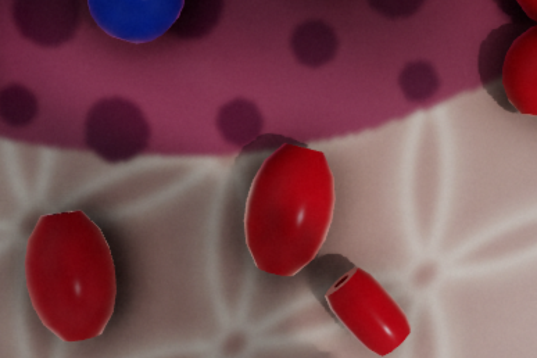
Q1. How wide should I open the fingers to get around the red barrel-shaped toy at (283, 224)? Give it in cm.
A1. 1.6

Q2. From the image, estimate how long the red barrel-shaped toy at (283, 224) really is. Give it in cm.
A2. 2.3

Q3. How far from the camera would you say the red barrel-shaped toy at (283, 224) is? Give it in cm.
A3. 12.0

